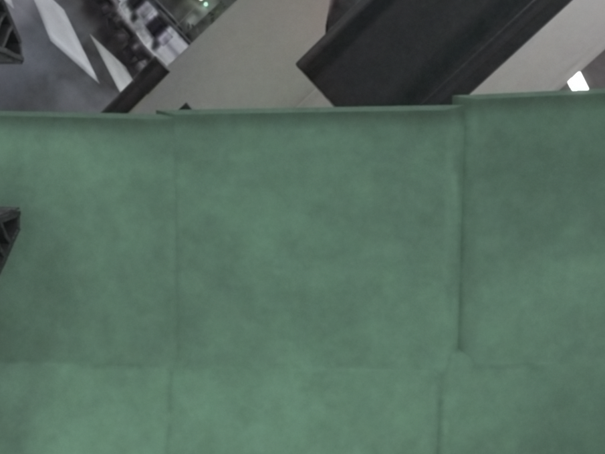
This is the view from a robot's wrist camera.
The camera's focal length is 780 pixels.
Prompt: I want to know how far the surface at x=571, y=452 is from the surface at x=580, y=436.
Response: about 0.2 in

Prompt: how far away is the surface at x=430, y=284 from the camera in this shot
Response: about 8.4 in

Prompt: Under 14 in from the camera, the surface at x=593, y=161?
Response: yes

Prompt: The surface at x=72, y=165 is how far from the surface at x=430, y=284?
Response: about 4.1 in

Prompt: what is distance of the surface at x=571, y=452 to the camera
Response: about 8.5 in

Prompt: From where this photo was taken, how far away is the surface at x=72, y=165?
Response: about 8.5 in

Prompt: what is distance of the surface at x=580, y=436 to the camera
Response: about 8.5 in

